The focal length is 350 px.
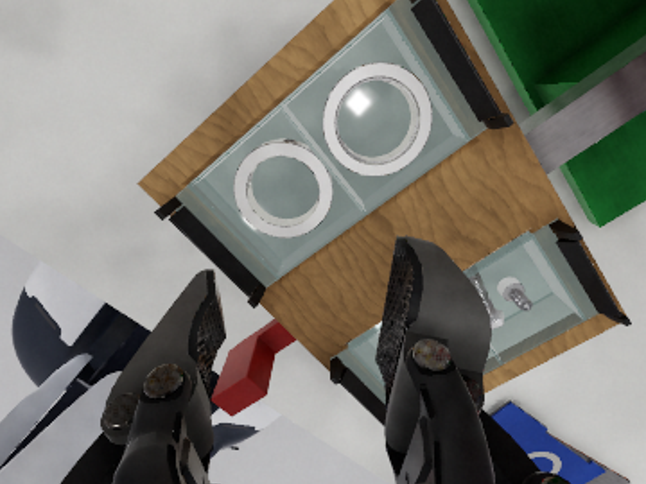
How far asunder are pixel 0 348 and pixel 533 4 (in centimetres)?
163.4

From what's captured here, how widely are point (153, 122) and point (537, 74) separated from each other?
0.237m

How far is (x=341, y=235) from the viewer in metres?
0.173

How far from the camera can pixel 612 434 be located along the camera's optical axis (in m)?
0.335

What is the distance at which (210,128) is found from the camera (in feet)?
0.495

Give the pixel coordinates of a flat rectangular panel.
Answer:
(614, 483)

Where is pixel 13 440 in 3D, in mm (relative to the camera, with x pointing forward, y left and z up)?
(389, 336, -212)

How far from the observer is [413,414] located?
0.087 meters

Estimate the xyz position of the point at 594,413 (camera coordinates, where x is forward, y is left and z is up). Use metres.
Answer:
(0.324, -0.251, -0.155)

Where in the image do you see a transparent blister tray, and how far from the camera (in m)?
(555, 302), 0.207 m

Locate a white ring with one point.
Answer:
(295, 151)

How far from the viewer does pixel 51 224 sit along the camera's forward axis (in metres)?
0.254

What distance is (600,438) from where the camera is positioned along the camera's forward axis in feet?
1.107

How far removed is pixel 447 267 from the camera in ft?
0.294

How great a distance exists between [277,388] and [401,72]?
0.276 m

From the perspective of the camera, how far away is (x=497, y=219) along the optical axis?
0.547 ft

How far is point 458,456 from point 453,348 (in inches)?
1.18

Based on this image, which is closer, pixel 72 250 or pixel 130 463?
pixel 130 463
